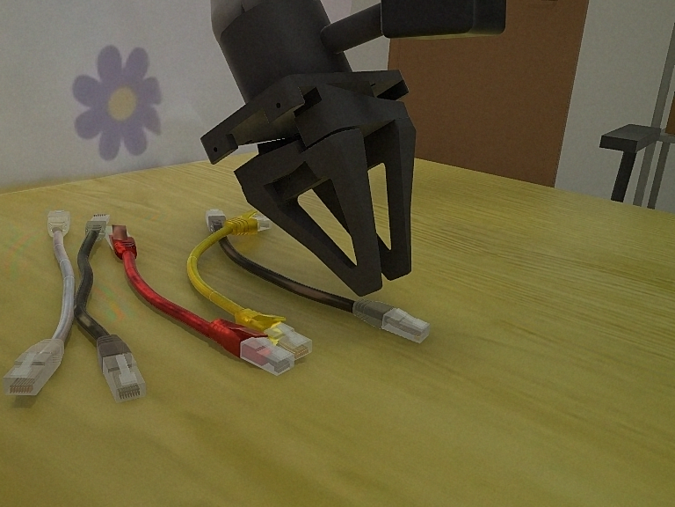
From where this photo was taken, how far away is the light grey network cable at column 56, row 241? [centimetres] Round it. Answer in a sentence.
From the viewpoint of this photo, the light grey network cable at column 56, row 241 is 41 centimeters away.

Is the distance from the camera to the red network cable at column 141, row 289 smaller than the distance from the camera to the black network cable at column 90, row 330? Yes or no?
No.

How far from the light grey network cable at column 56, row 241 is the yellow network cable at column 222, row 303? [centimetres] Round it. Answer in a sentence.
Taking depth into account, the yellow network cable at column 222, row 303 and the light grey network cable at column 56, row 241 are 14 centimeters apart.

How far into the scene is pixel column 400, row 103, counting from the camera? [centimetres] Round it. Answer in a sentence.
From where the picture was taken, pixel column 400, row 103 is about 34 centimeters away.

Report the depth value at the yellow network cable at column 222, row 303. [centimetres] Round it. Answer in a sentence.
The yellow network cable at column 222, row 303 has a depth from the camera of 34 centimeters.

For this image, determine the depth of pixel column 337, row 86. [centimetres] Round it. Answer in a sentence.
The camera sees pixel column 337, row 86 at a depth of 30 centimeters.

